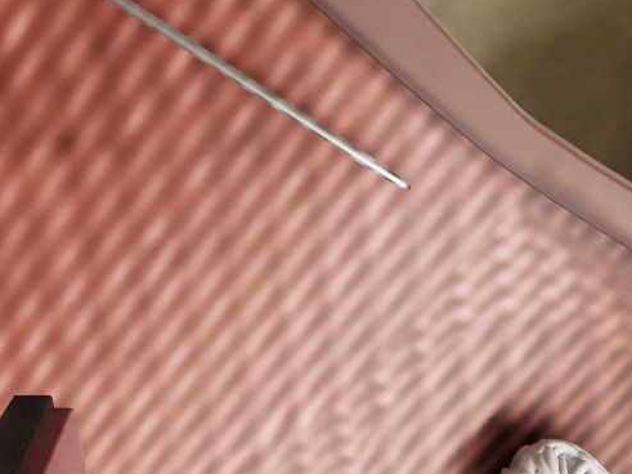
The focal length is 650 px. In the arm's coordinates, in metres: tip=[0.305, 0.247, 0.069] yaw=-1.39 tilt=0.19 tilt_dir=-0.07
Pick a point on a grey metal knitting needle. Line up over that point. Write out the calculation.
Grey metal knitting needle: at (331, 138)
Where the gripper would land: (317, 280)
Error right in the image: about 0.002 m
Error up in the image: about 0.033 m
Image right, in the arm's axes = (cos(yaw), sin(yaw)) = (cos(-1.39), sin(-1.39)) = (0.180, -0.984)
Image up, in the arm's axes = (-sin(yaw), cos(yaw)) = (0.984, 0.180)
Move = error right * image right + error up * image up = 0.002 * (0.180, -0.984) + 0.033 * (0.984, 0.180) = (0.033, 0.004) m
Goal = tip + move = (0.305, 0.247) + (0.033, 0.004) = (0.338, 0.251) m
Length of the move = sqrt(0.033^2 + 0.004^2) = 0.033 m
Lined up already (within 0.02 m)? 0.033 >= 0.02, so no
